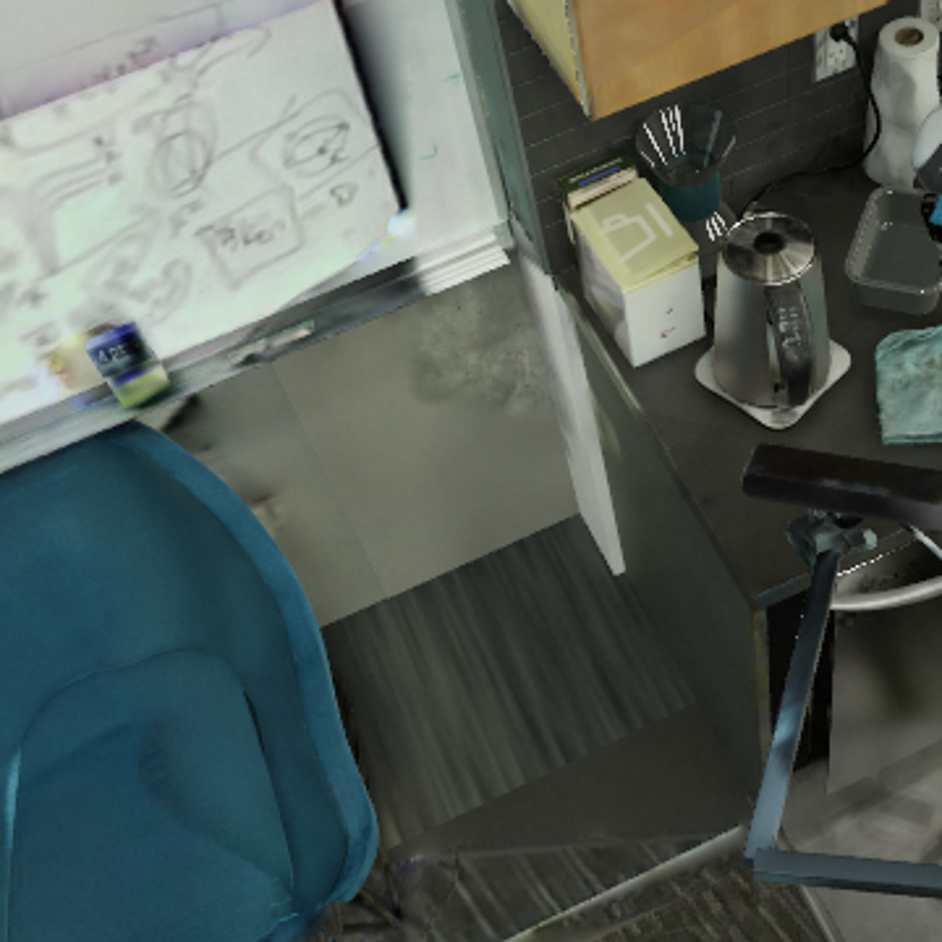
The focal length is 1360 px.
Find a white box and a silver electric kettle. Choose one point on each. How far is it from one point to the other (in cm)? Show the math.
White box: at (637, 278), depth ~ 171.6 cm
Silver electric kettle: at (757, 325), depth ~ 163.6 cm
Difference across the image ~ 15.9 cm
Depth difference = 171.6 - 163.6 = 8.0 cm
Total distance = sqrt(difference across the image**2 + depth difference**2) = sqrt(15.9**2 + 8.0**2) = 17.8 cm
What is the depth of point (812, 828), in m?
2.329
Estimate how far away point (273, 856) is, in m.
2.029
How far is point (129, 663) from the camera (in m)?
2.246
